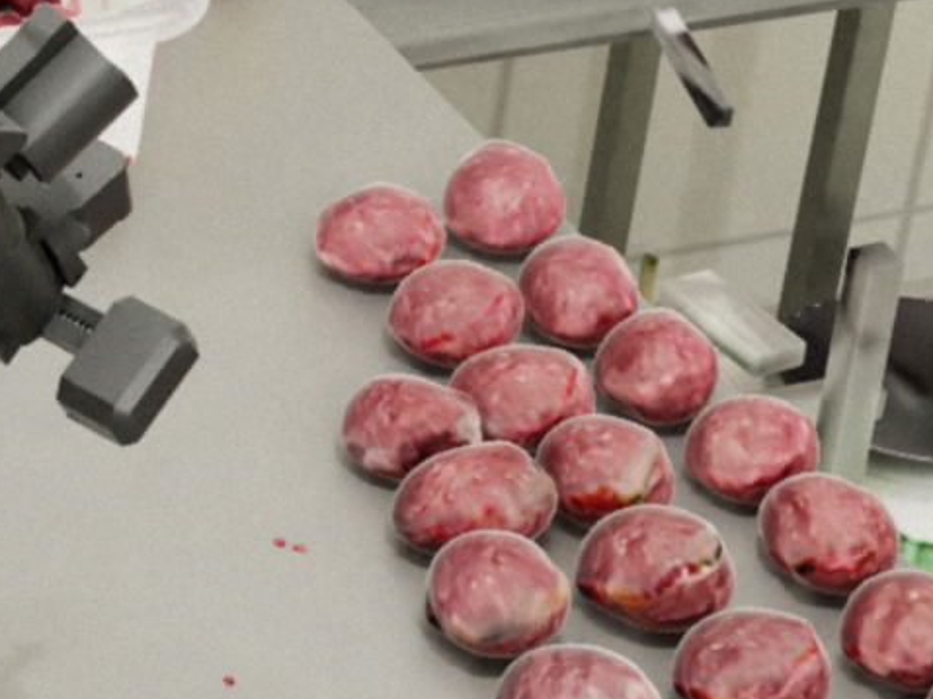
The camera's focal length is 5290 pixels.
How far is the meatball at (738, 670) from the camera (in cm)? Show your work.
Physical span ≈ 7.8 cm
Edge pixels: (671, 670), (831, 670)
Span in pixels = 831 − 671 = 160 px
Depth = focal length × physical span / span in pixels = 5290 × 7.8 / 160 = 257.9 cm
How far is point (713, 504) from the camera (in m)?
2.781
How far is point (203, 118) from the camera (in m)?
3.075
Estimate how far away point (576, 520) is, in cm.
274.3
